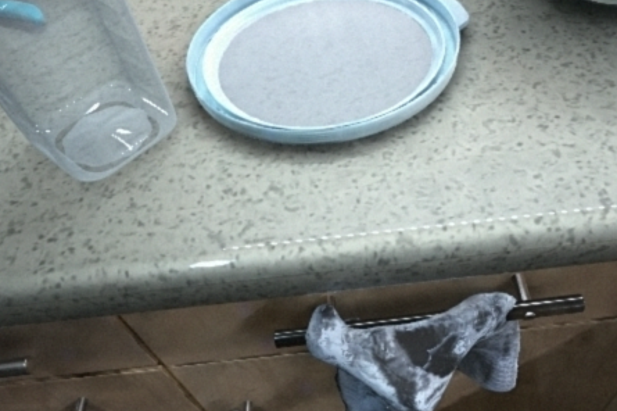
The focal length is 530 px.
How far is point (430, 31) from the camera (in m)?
0.39
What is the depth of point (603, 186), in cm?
29.5
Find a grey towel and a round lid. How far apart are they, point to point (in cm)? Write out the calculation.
Grey towel: at (390, 374), depth ≈ 30.3 cm
Round lid: at (377, 53), depth ≈ 37.5 cm
Offset across the image ≈ 21.1 cm
Depth offset = 37.5 - 30.3 = 7.2 cm
Distance = sqrt(offset across the image^2 + depth offset^2) = sqrt(21.1^2 + 7.2^2) = 22.3 cm
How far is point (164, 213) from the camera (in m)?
0.31
